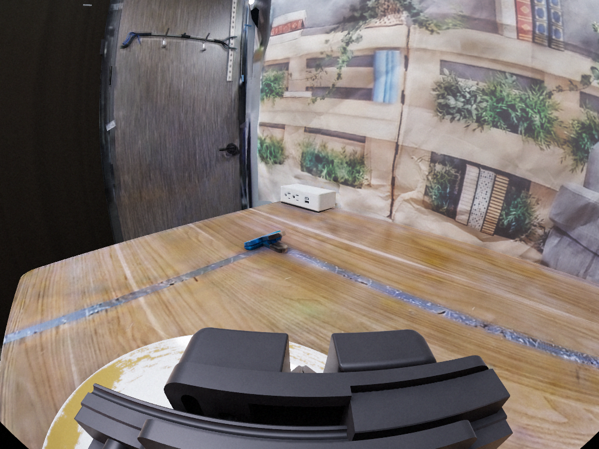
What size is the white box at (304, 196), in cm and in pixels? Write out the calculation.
Real size ≈ 15.2 cm
Edge pixels: (280, 192), (335, 203)
Size in pixels = √((335 − 280)² + (203 − 192)²) = 56 px
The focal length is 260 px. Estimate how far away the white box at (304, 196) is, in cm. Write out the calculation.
Depth = focal length × real size ÷ size in pixels = 260 × 15.2 ÷ 56 = 70.6 cm
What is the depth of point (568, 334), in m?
0.18
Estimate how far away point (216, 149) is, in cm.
188.5
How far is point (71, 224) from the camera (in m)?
1.15
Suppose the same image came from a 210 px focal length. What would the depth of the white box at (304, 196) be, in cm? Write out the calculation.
Depth = focal length × real size ÷ size in pixels = 210 × 15.2 ÷ 56 = 57.0 cm
